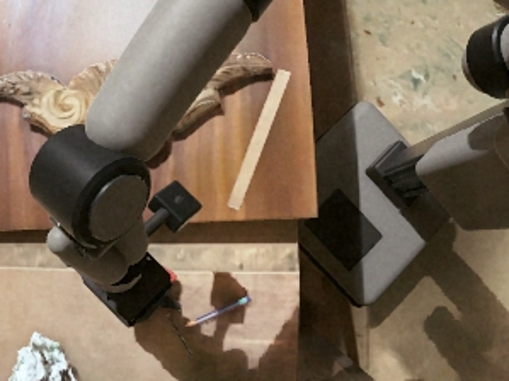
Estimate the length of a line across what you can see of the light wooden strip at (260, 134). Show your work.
Real span ≈ 20.1 cm
Edge pixels: (233, 207), (284, 71)
Apparent span = √((284 - 233)² + (207 - 71)²) = 145 px
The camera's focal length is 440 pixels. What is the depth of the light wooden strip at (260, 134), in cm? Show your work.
Depth = focal length · real span / apparent span = 440 · 20.1 / 145 = 61.0 cm
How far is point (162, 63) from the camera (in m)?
0.236
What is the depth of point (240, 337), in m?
0.600
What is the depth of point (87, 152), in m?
0.240
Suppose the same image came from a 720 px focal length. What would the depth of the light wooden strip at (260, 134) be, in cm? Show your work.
Depth = focal length · real span / apparent span = 720 · 20.1 / 145 = 99.8 cm
